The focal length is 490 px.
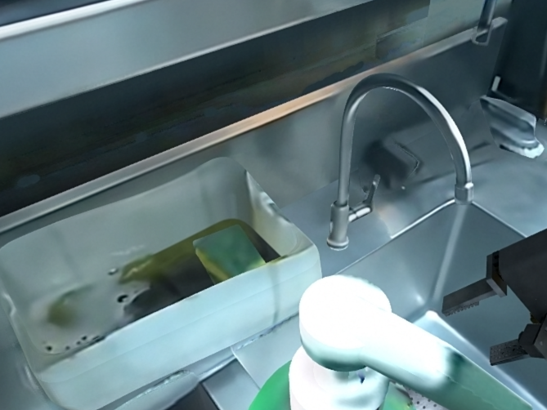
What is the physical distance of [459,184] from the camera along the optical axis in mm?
497

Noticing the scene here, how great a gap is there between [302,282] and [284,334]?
0.174 meters

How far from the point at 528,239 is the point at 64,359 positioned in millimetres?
447

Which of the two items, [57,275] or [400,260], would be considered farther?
[400,260]

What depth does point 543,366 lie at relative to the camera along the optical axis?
0.796 m

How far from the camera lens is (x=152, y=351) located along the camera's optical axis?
50.2 cm

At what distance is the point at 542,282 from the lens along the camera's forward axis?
41.4 centimetres

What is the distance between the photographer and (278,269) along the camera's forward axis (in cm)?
54.4

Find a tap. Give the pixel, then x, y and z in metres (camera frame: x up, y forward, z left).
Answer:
[405, 86], at (0.120, 0.504, -0.136)

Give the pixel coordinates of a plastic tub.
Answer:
(91, 280)

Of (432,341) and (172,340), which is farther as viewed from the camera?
(172,340)

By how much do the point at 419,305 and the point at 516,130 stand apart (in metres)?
0.378

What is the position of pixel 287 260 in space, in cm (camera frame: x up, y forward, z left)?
(-6.3, 55.0, -1.6)

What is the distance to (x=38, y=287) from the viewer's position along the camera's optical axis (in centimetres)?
60.1

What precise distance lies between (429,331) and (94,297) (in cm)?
64.4

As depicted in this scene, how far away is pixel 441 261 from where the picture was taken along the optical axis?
898 millimetres

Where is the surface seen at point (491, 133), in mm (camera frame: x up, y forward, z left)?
(134, 914, -412)

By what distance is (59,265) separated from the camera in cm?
60.4
